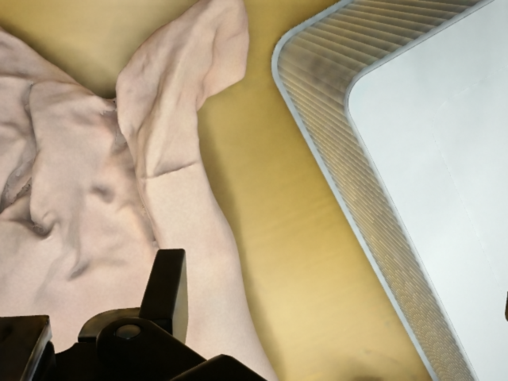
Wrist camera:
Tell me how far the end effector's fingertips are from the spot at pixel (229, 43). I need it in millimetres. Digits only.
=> 267
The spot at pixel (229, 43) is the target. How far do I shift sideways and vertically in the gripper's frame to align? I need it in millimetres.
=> 35 to the left, 36 up
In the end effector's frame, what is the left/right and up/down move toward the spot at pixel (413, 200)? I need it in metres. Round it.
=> 0.06 to the right, 0.03 down
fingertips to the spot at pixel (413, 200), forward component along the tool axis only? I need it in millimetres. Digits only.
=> 135
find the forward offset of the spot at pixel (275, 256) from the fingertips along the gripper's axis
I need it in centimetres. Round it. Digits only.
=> 29
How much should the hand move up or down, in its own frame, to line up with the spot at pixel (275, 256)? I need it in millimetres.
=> 136 down
